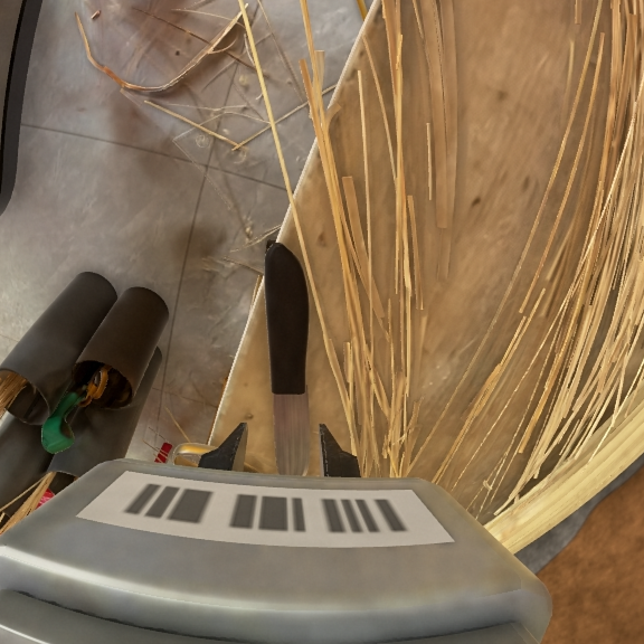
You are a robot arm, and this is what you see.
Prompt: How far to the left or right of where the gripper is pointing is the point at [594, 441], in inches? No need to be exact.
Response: Right: 10 in

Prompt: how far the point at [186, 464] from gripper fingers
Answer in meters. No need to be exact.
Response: 0.17 m

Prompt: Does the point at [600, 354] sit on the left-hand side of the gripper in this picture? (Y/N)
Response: N

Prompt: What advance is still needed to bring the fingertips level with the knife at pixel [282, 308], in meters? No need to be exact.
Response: 0.05 m

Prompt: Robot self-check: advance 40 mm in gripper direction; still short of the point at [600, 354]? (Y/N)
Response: Y

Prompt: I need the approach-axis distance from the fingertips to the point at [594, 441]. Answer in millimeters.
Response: 80 mm

